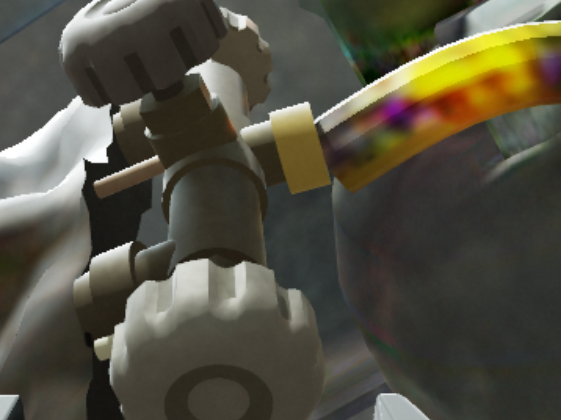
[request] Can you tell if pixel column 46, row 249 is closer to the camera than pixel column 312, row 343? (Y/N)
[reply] N
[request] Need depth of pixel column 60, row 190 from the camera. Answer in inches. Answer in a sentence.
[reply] Pixel column 60, row 190 has a depth from the camera of 6.4 inches.
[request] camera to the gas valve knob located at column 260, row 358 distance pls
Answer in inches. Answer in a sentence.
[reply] The camera is separated from the gas valve knob located at column 260, row 358 by 4.3 inches.
